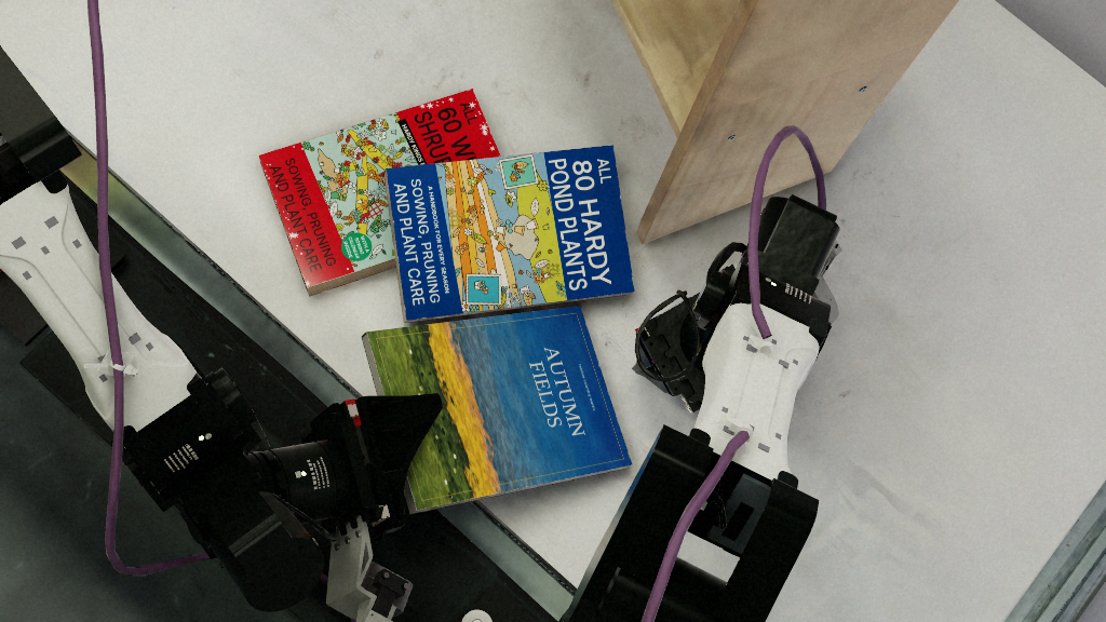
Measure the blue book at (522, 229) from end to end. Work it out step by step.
True size ≈ 20.1 cm
Edges: (393, 246), (624, 216)
Apparent size = √((624 − 393)² + (246 − 216)²) = 233 px
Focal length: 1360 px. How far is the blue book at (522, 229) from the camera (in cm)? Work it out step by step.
Distance from the camera = focal length × true size / apparent size = 1360 × 20.1 / 233 = 117.3 cm
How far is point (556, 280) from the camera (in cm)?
116.2
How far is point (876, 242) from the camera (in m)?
1.242
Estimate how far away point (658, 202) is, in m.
1.127
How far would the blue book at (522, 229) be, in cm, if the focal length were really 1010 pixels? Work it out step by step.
Distance from the camera = focal length × true size / apparent size = 1010 × 20.1 / 233 = 87.1 cm
